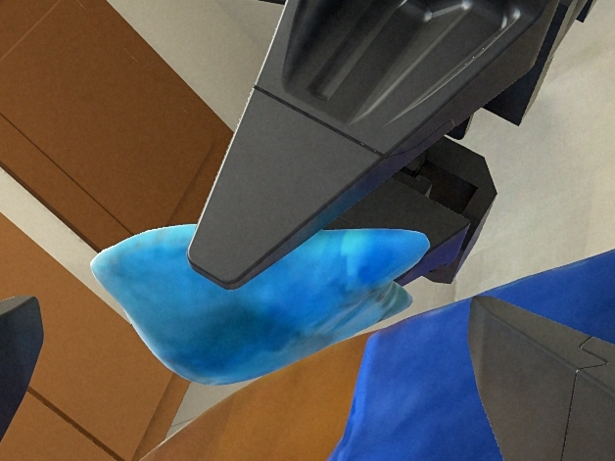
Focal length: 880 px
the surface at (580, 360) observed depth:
125 mm
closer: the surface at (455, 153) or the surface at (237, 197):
The surface at (237, 197)
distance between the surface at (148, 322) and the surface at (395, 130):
61 mm
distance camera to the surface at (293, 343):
176 mm
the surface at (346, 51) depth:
166 mm
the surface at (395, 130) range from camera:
157 mm
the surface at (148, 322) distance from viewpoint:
172 mm
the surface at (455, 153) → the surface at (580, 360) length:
147 mm
